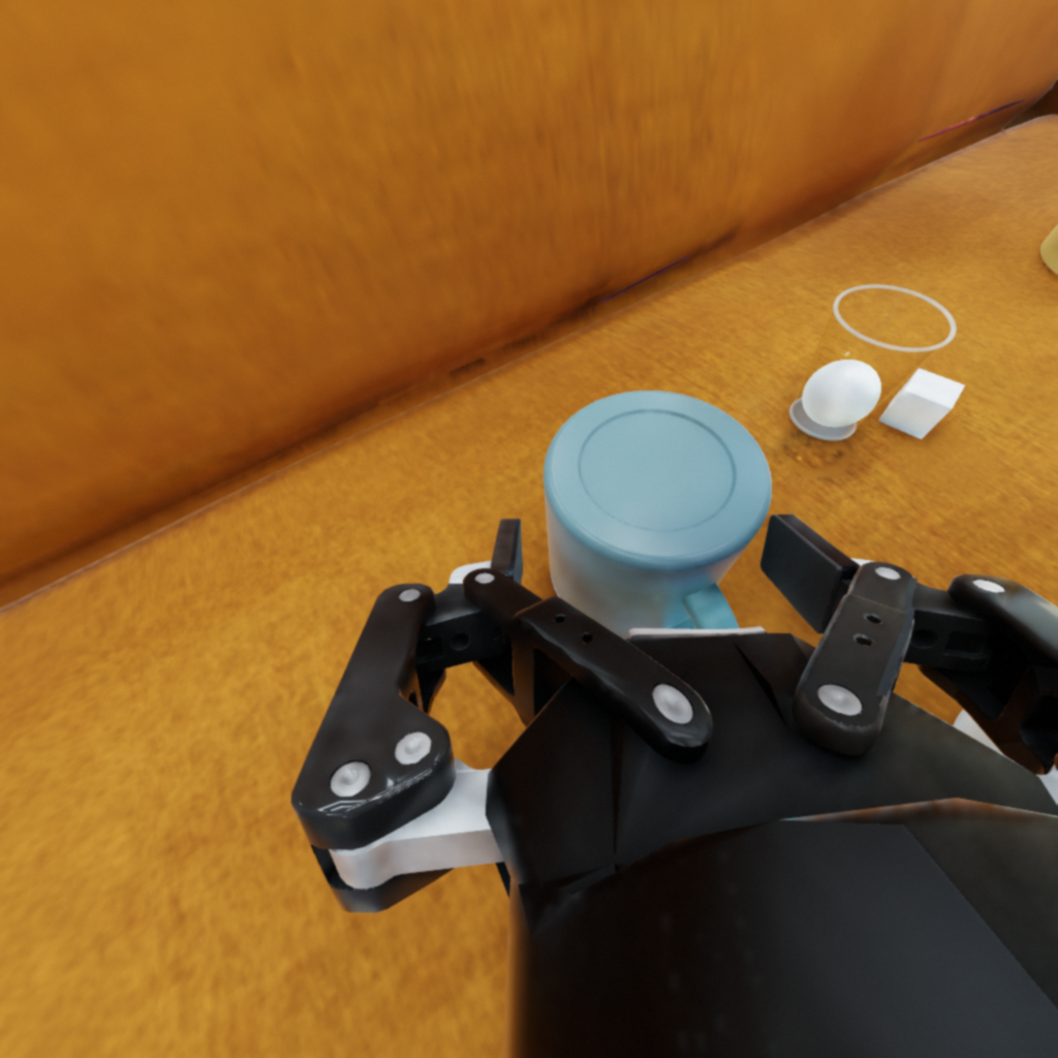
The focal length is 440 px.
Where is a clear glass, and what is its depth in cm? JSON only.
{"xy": [897, 340], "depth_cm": 23.9}
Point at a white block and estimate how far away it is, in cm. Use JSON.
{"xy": [908, 408], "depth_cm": 25.4}
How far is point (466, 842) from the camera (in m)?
0.067
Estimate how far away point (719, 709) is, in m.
0.075
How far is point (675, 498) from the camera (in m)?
0.153
